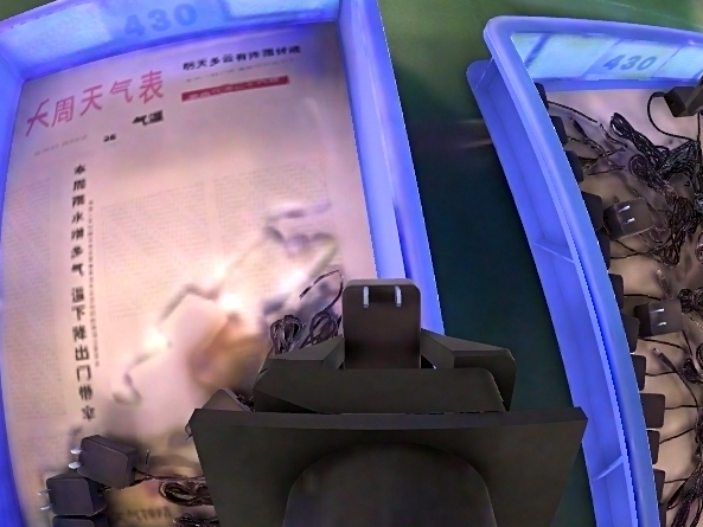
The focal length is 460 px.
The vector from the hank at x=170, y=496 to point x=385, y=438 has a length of thirty-one centimetres.
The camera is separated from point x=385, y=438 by ten centimetres.
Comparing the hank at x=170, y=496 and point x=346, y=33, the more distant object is point x=346, y=33.
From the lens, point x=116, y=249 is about thirty-eight centimetres away.
